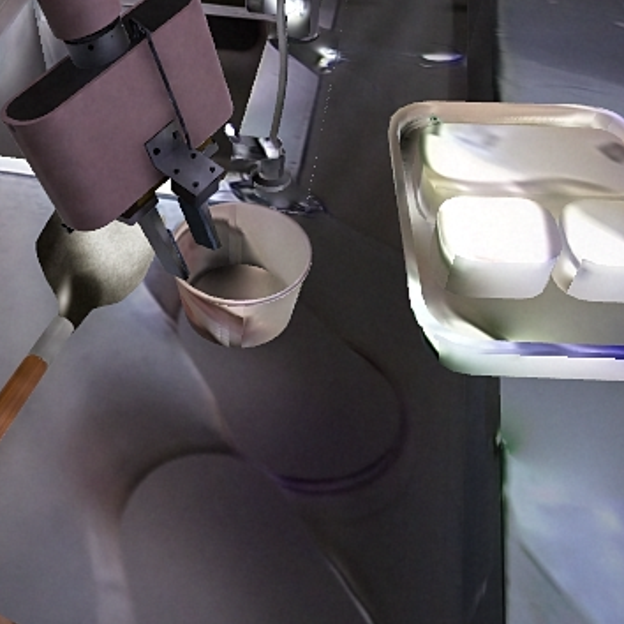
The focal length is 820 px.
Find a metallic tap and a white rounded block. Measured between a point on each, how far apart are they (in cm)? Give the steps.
Metallic tap: at (268, 175), depth ≈ 78.4 cm
White rounded block: at (527, 242), depth ≈ 50.6 cm
Offset across the image ≈ 16.9 cm
Depth offset = 78.4 - 50.6 = 27.8 cm
Distance = √(offset across the image² + depth offset²) = √(16.9² + 27.8²) = 32.5 cm
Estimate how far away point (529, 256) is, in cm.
49.8
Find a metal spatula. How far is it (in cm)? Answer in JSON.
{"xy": [90, 272], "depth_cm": 69.1}
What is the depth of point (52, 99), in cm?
46.8
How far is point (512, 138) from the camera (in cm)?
57.3
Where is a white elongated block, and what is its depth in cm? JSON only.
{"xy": [594, 170], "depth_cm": 55.0}
